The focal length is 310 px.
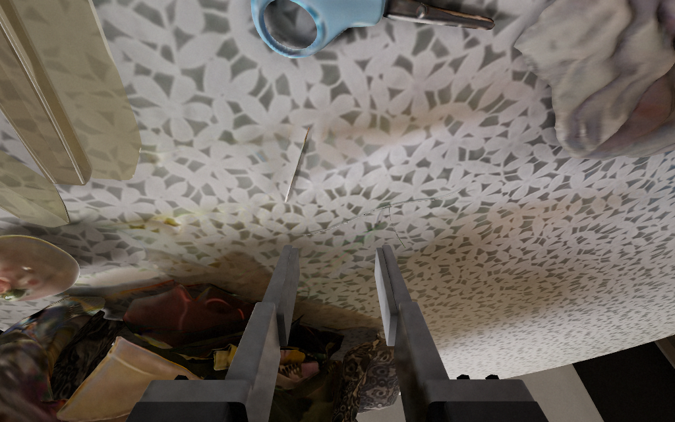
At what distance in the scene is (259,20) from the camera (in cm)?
11.7

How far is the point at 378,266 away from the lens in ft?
0.508

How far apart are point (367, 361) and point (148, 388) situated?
269 millimetres

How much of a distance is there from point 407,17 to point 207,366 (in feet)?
0.919

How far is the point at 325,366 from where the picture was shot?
0.316 meters

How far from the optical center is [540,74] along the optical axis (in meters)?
0.149

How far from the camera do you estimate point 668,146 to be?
18.6 centimetres

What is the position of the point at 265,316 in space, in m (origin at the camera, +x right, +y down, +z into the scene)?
(-0.025, 0.037, 0.110)

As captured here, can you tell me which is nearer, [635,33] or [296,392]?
[635,33]

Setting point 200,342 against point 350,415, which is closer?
point 350,415

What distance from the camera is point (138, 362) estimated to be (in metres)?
0.186

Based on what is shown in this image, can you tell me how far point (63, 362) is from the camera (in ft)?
0.847

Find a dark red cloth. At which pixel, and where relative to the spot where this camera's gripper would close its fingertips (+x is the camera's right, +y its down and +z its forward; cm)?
[151,315], offset (-14.6, 5.6, 8.0)

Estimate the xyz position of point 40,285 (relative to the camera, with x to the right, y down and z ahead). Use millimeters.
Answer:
(-184, 46, 194)

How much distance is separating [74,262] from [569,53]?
30.2 centimetres

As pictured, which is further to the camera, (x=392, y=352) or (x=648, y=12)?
(x=392, y=352)

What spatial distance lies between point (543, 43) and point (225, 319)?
0.889ft

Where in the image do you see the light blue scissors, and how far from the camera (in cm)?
[329, 23], 12.0 cm

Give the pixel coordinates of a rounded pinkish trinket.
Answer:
(26, 267)

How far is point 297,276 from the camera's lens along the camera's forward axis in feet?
0.524
